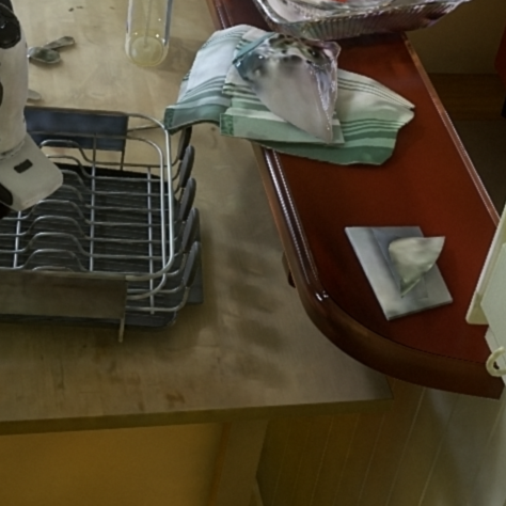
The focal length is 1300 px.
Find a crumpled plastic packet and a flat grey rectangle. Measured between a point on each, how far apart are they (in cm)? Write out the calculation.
Crumpled plastic packet: pixel (280, 72), depth ≈ 165.5 cm
Flat grey rectangle: pixel (396, 289), depth ≈ 145.7 cm
Difference across the image ≈ 30.7 cm
Depth difference = 165.5 - 145.7 = 19.8 cm
Total distance = √(difference across the image² + depth difference²) = √(30.7² + 19.8²) = 36.5 cm
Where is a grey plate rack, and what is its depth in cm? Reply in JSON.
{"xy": [101, 254], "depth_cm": 162.3}
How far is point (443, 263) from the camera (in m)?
1.511
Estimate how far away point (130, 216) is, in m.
1.691
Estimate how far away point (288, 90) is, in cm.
165.2
